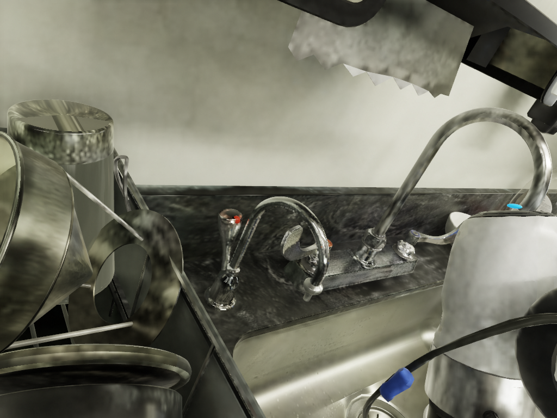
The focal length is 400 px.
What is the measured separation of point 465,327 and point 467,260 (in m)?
0.06

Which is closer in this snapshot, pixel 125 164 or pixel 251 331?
pixel 125 164

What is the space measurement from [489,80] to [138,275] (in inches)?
24.10

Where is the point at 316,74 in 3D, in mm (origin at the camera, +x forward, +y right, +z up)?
(448, 42, 148)

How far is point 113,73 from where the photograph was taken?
33.3 cm

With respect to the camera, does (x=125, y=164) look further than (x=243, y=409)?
Yes

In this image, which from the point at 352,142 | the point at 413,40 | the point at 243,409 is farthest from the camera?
the point at 352,142

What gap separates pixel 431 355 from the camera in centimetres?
25.7

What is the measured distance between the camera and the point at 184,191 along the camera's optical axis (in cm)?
43.6

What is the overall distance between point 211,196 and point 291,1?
0.31 m

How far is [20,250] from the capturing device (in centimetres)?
15.5

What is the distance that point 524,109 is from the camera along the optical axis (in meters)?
0.77

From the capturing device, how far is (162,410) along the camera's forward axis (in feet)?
0.55

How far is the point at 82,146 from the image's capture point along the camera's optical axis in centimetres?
24.7

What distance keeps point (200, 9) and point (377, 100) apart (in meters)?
0.27

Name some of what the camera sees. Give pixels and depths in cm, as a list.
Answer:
- faucet handle [415,238]: 64.8 cm
- metal pot [40,220]: 16.4 cm

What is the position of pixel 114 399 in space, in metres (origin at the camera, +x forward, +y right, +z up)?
(0.152, -0.062, -0.072)

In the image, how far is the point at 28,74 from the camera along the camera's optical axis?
302mm
